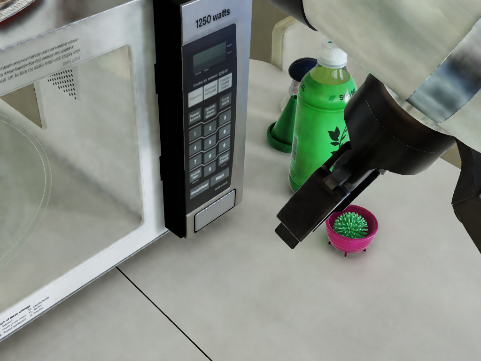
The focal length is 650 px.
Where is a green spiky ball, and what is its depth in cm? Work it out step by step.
Location: (353, 223)
Edge pixels: (333, 223), (366, 227)
Size in the image = sqrt((366 - 333)**2 + (227 - 223)**2) = 33 px
Actual size ~ 3.8 cm
Depth = focal length * actual size / size in the image = 650 * 3.8 / 33 = 74.8 cm
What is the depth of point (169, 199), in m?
0.682
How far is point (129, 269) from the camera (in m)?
0.711
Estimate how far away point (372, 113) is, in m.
0.426
